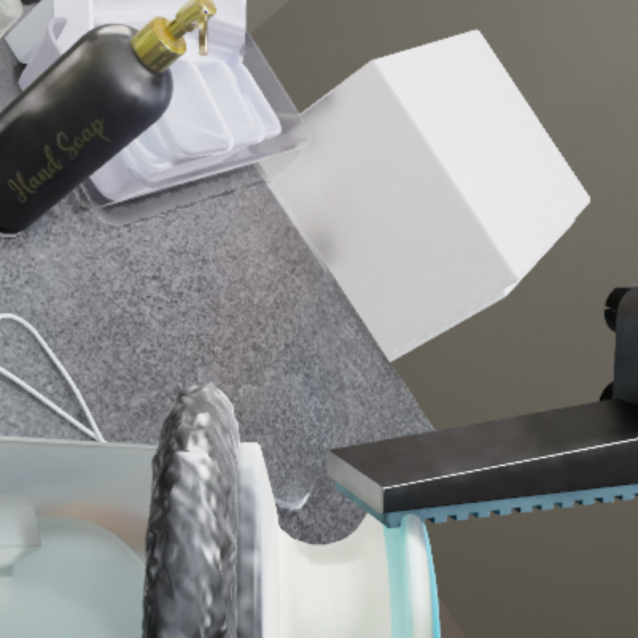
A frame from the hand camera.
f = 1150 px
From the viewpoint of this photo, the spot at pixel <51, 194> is 73.7 centimetres away.
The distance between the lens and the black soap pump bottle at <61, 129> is 69.5 centimetres.
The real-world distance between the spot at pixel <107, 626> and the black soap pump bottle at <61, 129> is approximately 36.9 centimetres.
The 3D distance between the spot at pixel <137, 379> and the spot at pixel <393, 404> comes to 33.0 centimetres.
